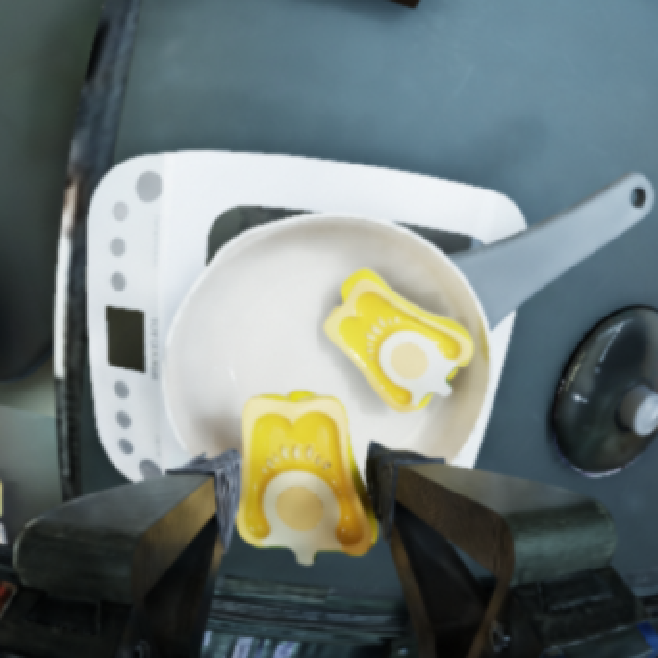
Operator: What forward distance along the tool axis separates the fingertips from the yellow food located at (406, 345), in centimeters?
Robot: 2.9
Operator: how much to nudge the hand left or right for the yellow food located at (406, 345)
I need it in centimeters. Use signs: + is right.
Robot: 3.6
